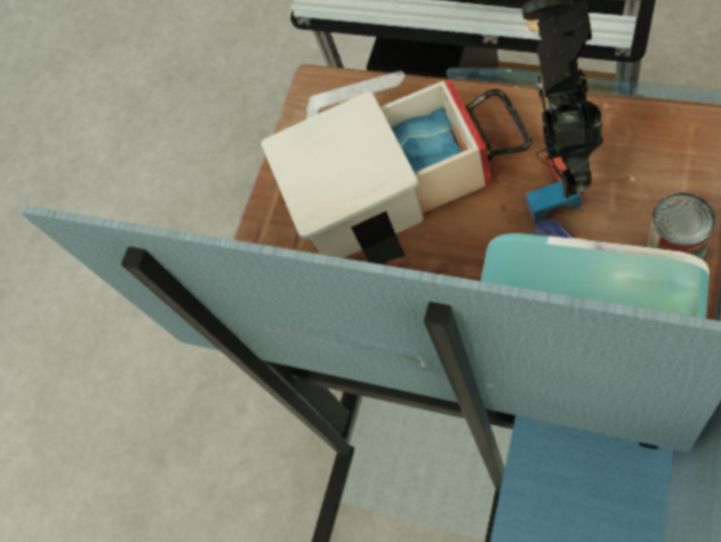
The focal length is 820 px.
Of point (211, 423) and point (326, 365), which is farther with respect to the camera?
point (211, 423)

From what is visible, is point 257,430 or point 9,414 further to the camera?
point 9,414

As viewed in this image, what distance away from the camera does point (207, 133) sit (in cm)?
202.2

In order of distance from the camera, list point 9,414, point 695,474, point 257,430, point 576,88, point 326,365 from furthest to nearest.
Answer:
point 9,414
point 257,430
point 326,365
point 695,474
point 576,88

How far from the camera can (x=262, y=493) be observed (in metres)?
1.63

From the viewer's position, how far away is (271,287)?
0.82 m

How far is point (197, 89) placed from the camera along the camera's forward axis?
2088 millimetres

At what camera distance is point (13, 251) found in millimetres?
2003

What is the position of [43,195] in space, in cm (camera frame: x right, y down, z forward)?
(-78.8, -18.7, 205.4)

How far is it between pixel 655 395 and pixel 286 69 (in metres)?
1.48

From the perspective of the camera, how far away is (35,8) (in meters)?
2.35

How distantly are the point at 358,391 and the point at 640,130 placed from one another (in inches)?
22.24

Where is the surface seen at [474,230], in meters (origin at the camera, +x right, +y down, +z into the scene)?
(0.141, -0.050, 1.010)

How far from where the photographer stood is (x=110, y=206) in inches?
78.55

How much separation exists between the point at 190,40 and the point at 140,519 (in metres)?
1.21

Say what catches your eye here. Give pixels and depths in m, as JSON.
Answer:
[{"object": "white box", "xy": [332, 161], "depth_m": 0.974}, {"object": "drawer", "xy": [474, 167], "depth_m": 0.986}, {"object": "blue block", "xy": [538, 203], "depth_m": 0.973}]

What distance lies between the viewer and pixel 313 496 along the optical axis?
1.60 m

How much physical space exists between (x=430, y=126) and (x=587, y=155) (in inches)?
9.00
